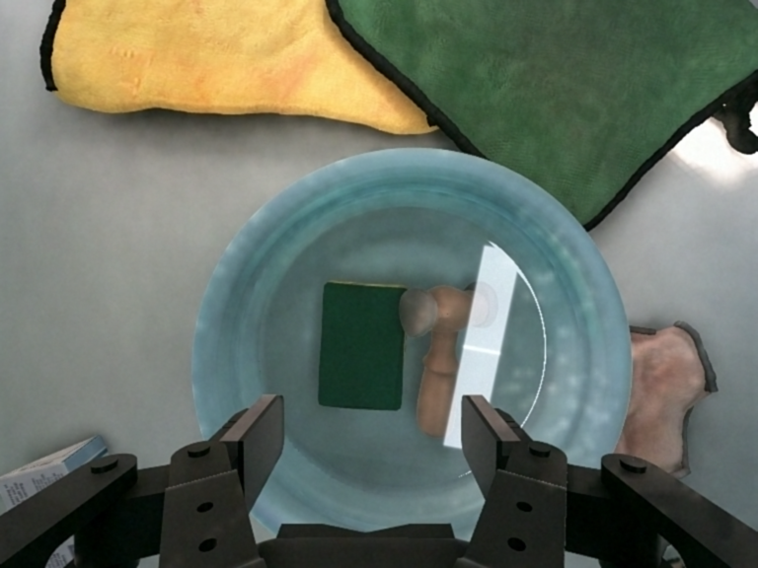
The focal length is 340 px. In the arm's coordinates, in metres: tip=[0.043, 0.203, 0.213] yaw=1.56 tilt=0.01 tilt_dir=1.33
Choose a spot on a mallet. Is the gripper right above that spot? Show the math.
Mallet: at (422, 319)
Going straight down, the gripper lands at: (374, 348)
Offset right in the image ≈ 0.033 m
Offset up in the image ≈ 0.021 m
Image right, in the arm's axes = (cos(yaw), sin(yaw)) = (cos(1.56), sin(1.56)) = (0.011, 1.000)
Image up, in the arm's axes = (-sin(yaw), cos(yaw)) = (-1.000, 0.011)
Move = offset right · image right + offset up · image up = 0.033 · (0.011, 1.000) + 0.021 · (-1.000, 0.011) = (-0.021, 0.033) m
New position = tip + move = (0.043, 0.203) + (-0.021, 0.033) = (0.022, 0.236) m
Distance to move = √((-0.021)² + 0.033²) = 0.039 m
Lined up (within 0.02 m)? 0.039 ≥ 0.02, so no
